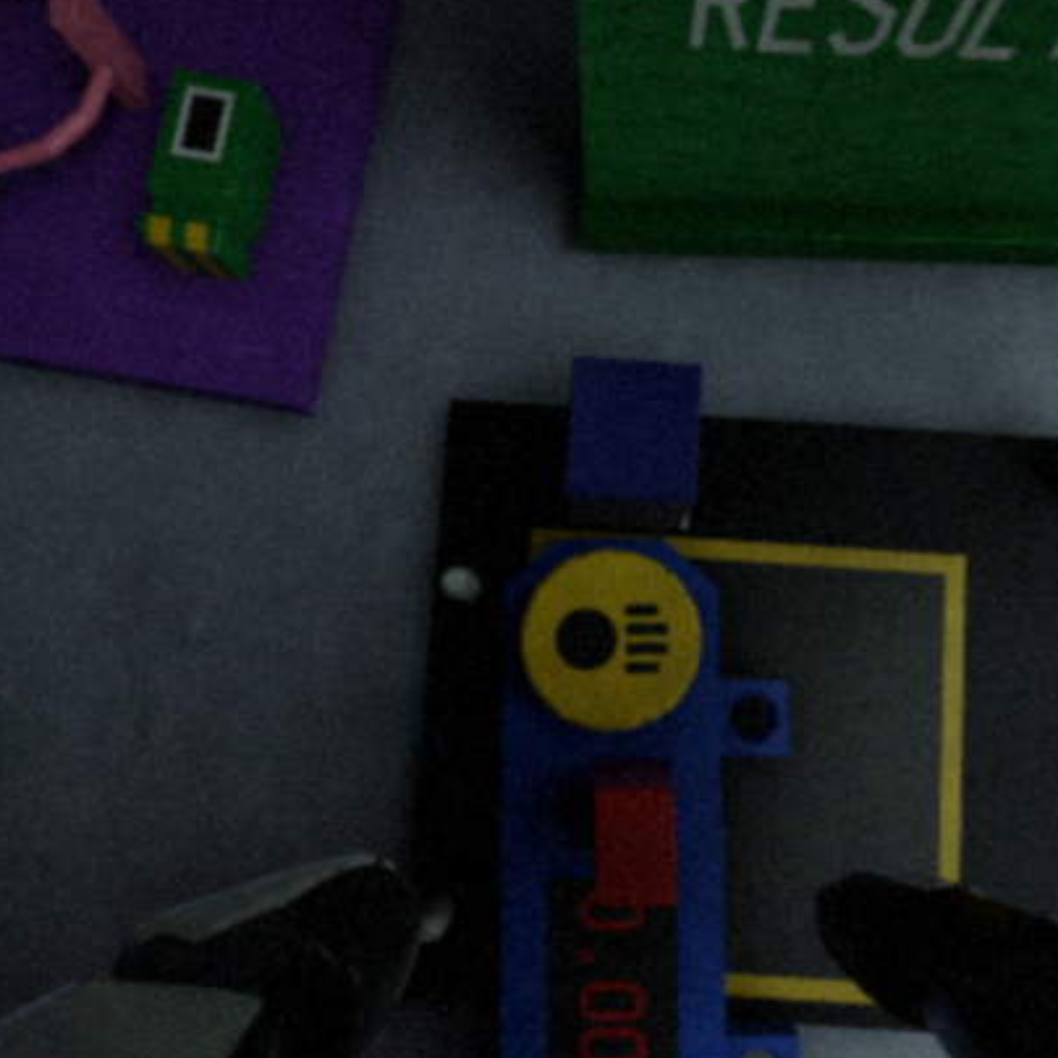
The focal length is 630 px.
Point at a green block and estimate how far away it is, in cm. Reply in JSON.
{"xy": [226, 145], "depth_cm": 15.0}
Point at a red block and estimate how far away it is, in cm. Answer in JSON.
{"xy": [635, 794], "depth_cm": 11.0}
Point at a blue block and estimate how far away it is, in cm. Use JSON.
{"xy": [619, 449], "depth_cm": 13.3}
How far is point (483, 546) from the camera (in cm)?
16.0
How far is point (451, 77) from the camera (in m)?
0.18
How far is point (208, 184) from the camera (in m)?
0.15
